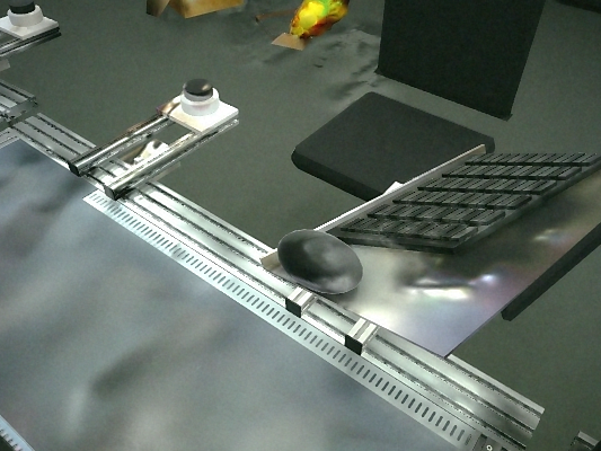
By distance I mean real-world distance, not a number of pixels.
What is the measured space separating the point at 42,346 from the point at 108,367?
0.380ft

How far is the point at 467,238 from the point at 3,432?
0.67 metres

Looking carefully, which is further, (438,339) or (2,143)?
(2,143)

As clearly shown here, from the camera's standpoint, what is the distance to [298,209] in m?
2.20

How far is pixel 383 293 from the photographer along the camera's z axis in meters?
0.45

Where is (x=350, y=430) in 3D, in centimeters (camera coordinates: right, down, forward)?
(6.9, 28.2, 73.7)

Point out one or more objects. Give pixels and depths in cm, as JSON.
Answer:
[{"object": "keyboard", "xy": [431, 213], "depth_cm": 50.8}, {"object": "computer mouse", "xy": [329, 262], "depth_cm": 45.1}]

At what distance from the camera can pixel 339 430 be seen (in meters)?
0.74

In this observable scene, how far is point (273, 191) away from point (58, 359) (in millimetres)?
1523

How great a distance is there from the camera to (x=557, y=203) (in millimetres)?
489

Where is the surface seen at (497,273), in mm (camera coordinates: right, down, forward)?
(162, 39, 433)

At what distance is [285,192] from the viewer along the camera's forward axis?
227.7cm

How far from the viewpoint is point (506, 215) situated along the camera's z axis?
0.48 metres

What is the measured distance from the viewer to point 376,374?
0.80m

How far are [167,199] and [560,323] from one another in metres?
1.41

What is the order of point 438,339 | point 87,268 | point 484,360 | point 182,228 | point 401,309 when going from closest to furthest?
point 438,339, point 401,309, point 87,268, point 182,228, point 484,360

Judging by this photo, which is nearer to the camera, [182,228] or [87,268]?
[87,268]

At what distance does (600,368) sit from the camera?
166.7cm
